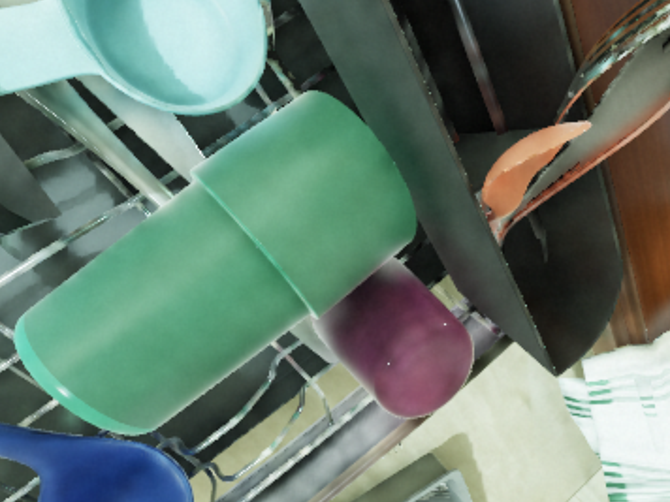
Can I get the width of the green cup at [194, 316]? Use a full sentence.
To fit around the green cup at [194, 316], the fingers should spread 6.7 centimeters.
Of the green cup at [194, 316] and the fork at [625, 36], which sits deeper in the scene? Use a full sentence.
In this photo, of the green cup at [194, 316] and the fork at [625, 36], the more distant one is the green cup.
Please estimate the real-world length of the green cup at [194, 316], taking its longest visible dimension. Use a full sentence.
The overall length of the green cup at [194, 316] works out to 13.9 centimeters.
